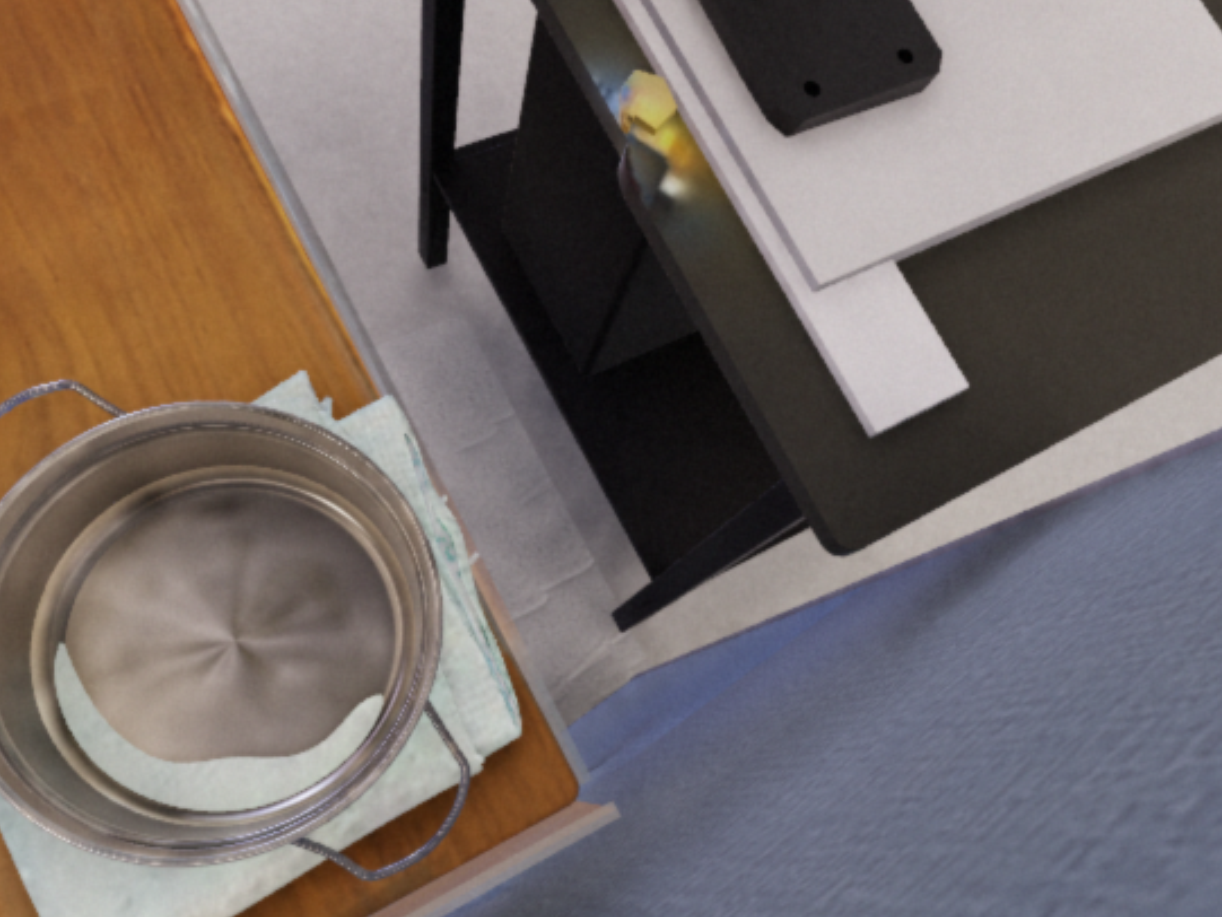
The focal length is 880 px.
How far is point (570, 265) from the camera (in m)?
0.726
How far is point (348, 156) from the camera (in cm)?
101.8
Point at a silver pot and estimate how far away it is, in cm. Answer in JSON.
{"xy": [127, 538], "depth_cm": 21.7}
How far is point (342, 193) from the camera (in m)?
1.005
